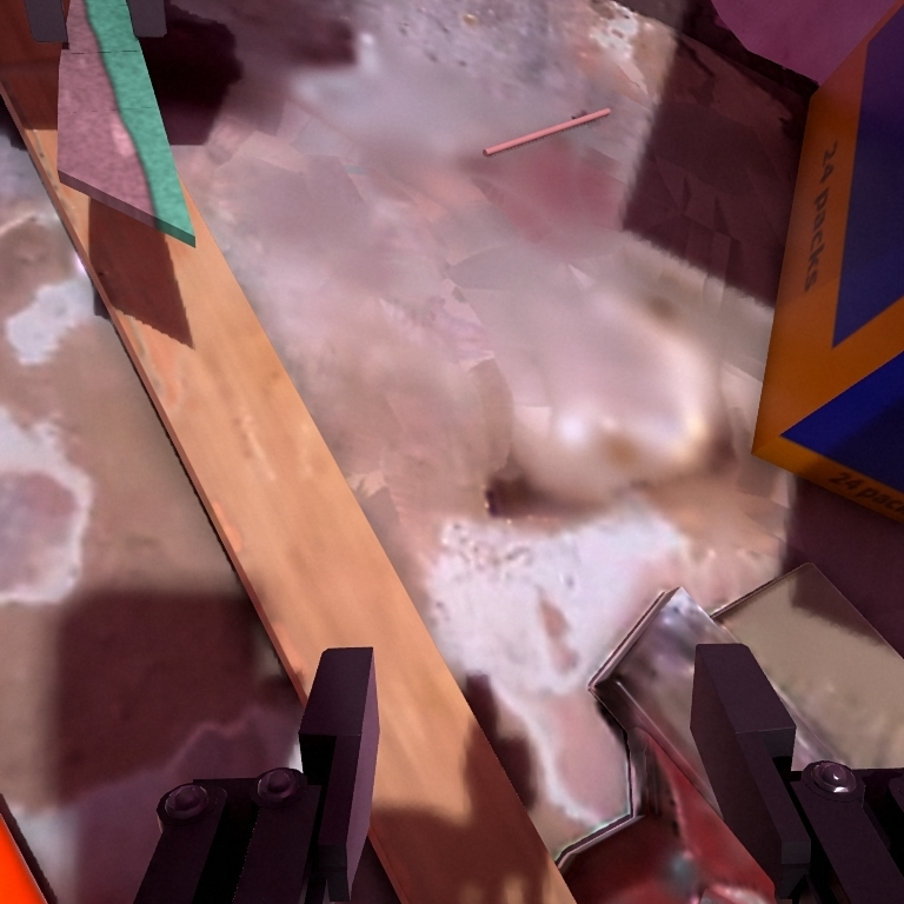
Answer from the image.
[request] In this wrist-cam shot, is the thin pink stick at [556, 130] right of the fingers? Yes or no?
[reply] Yes
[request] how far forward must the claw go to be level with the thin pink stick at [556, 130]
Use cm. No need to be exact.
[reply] 28 centimeters
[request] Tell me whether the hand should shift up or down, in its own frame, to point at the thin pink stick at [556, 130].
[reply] Up
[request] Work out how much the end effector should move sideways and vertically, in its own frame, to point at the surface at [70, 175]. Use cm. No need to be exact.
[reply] 9 centimeters to the left / 7 centimeters up
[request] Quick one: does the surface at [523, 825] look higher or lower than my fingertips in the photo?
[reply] Lower
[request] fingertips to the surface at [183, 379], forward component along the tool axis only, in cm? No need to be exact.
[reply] 13 centimeters
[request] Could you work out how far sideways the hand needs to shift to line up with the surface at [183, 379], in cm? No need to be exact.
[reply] 9 centimeters to the left
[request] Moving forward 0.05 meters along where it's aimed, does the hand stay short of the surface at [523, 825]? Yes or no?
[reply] Yes
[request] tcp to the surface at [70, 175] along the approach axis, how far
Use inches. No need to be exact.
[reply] 3 inches
